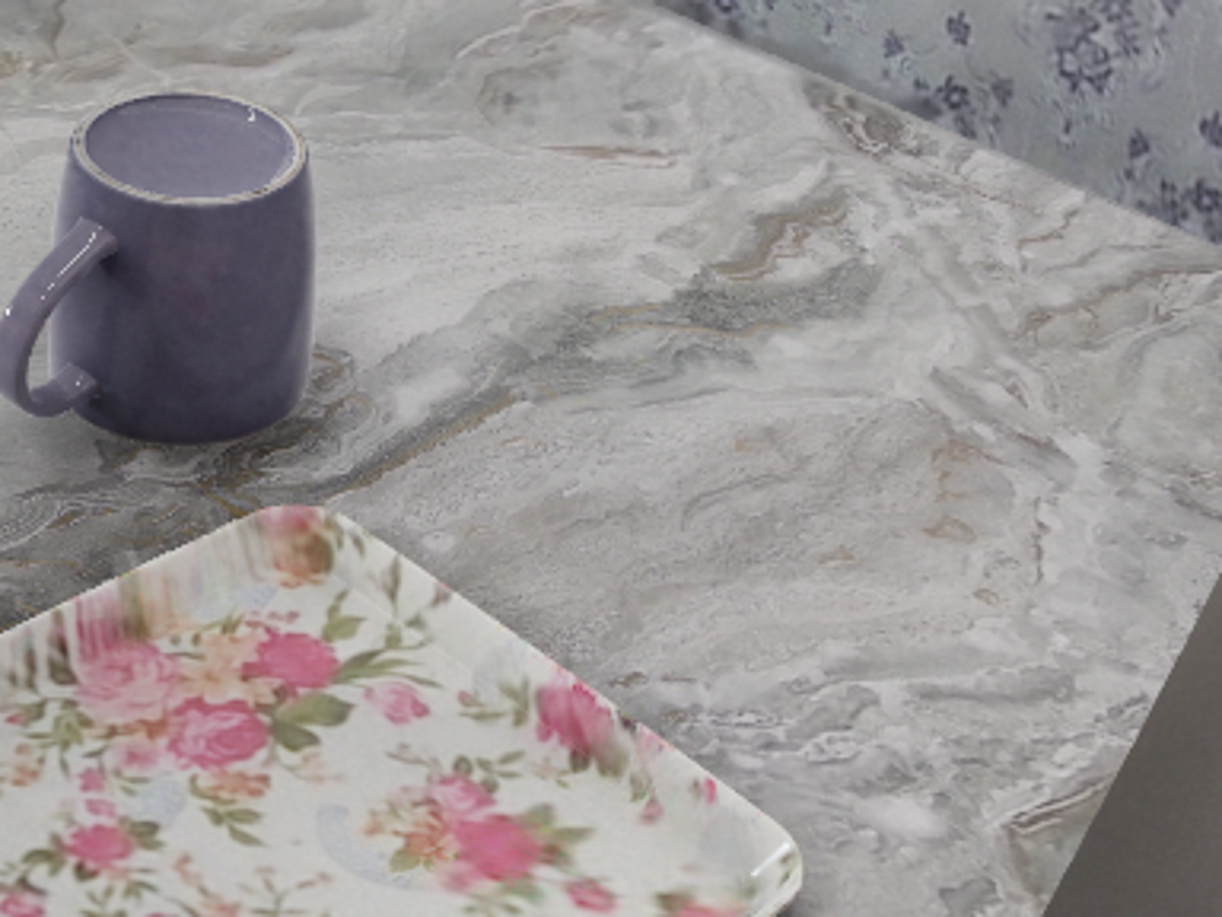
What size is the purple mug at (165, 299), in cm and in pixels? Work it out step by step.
Real size ≈ 11.7 cm
Edge pixels: (130, 442), (217, 92)
Size in pixels = √((217 − 130)² + (442 − 92)²) = 361 px
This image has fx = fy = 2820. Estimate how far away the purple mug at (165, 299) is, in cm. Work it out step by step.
Distance from the camera = focal length × real size ÷ size in pixels = 2820 × 11.7 ÷ 361 = 91.4 cm
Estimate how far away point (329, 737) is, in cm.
78.8
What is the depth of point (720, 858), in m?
0.760
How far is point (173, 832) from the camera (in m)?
0.752
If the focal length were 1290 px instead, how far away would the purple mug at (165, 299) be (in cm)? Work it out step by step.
Distance from the camera = focal length × real size ÷ size in pixels = 1290 × 11.7 ÷ 361 = 41.8 cm
